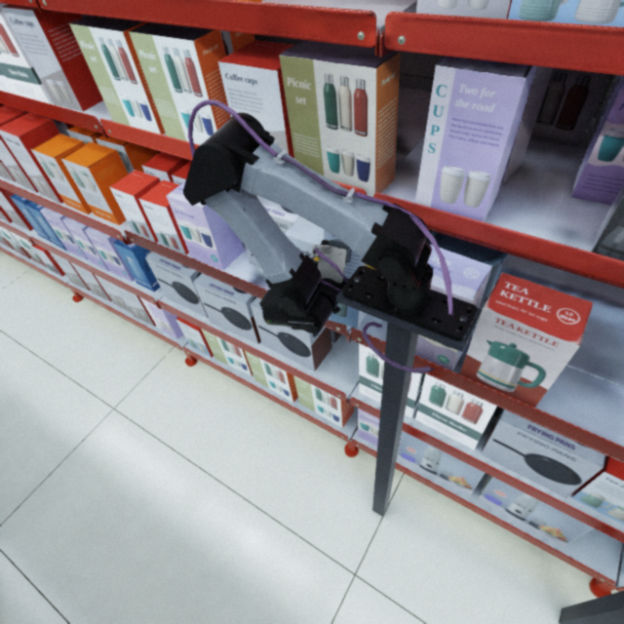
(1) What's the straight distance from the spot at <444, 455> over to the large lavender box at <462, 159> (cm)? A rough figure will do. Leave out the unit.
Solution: 92
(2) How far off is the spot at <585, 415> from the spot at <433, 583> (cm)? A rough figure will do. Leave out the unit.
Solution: 82
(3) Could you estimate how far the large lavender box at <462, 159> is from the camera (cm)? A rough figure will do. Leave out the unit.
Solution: 71
